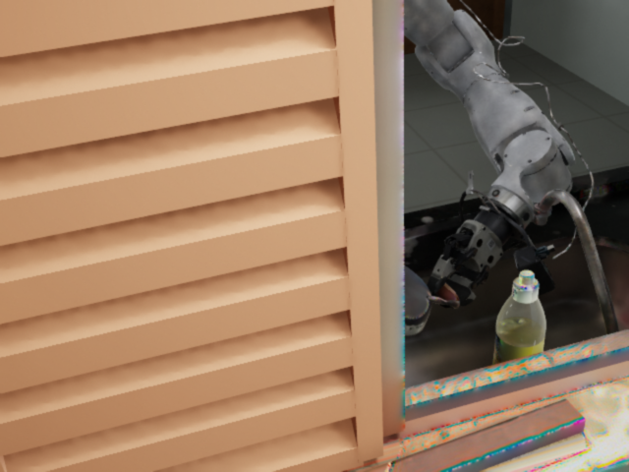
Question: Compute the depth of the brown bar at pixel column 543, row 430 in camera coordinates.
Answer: approximately 0.683 metres

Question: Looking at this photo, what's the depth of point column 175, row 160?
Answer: approximately 0.479 metres

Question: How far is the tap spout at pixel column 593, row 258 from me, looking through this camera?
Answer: approximately 0.875 metres

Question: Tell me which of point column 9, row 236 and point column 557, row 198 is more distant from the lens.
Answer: point column 557, row 198

